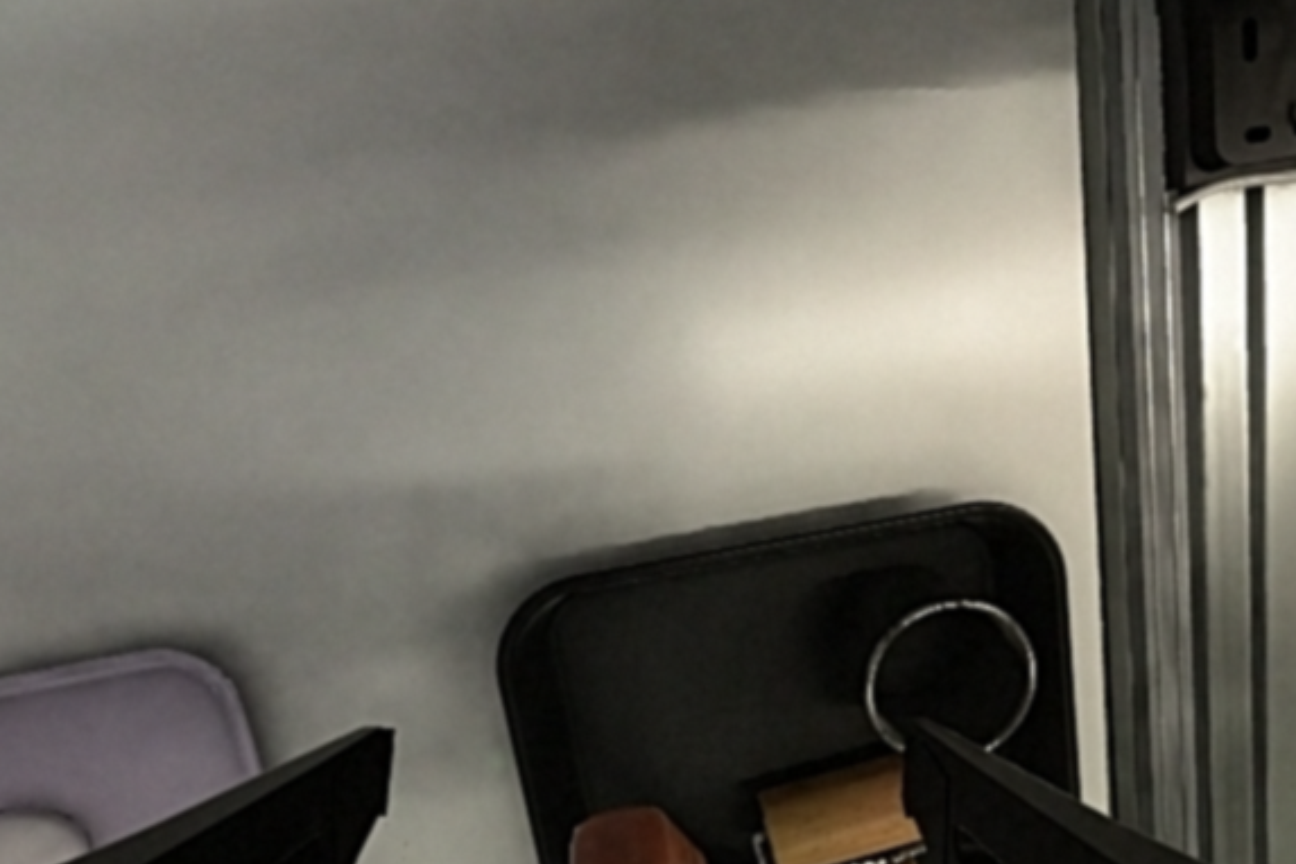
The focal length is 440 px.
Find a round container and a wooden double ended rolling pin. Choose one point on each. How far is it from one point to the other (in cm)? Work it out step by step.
Round container: pixel (989, 690), depth ≈ 19.2 cm
Wooden double ended rolling pin: pixel (797, 819), depth ≈ 19.3 cm
Offset across the image ≈ 10.1 cm
Depth offset = 19.3 − 19.2 = 0.1 cm
Distance = √(offset across the image² + depth offset²) = √(10.1² + 0.1²) = 10.1 cm
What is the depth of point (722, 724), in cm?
21.1
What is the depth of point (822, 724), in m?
0.214
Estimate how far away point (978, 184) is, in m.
0.192
